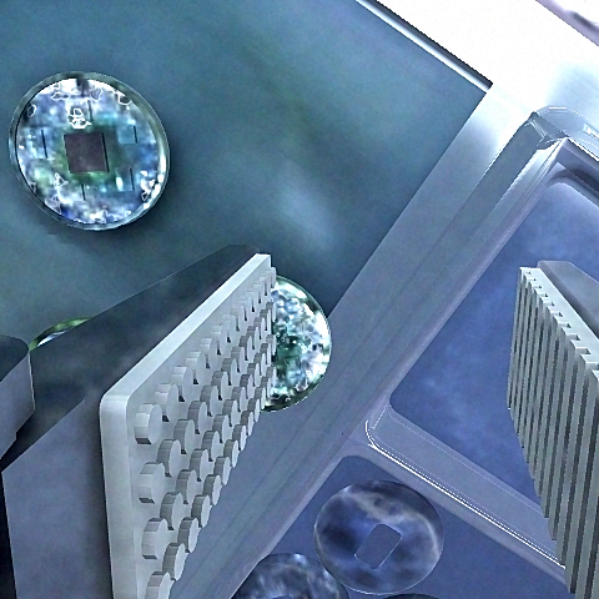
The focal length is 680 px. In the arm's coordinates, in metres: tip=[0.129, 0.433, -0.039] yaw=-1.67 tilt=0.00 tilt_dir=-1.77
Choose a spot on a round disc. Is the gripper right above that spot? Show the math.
Round disc: pixel (332, 535)
Where the gripper would land: (397, 282)
Gap right in the picture ≈ -0.011 m
Gap up in the picture ≈ -0.055 m
Picture right, in the arm's axes = (cos(yaw), sin(yaw)) = (cos(-1.67), sin(-1.67)) = (-0.099, -0.995)
Picture up, in the arm's axes = (-sin(yaw), cos(yaw)) = (0.995, -0.099)
Move = gap right · picture right + gap up · picture up = -0.011 · (-0.099, -0.995) + (-0.055) · (0.995, -0.099) = (-0.054, 0.016) m
Target = tip + move = (0.129, 0.433) + (-0.054, 0.016) = (0.075, 0.449) m
Length of the move = √((-0.054)² + 0.016²) = 0.056 m
Lined up (within 0.02 m)? 0.056 ≥ 0.02, so no
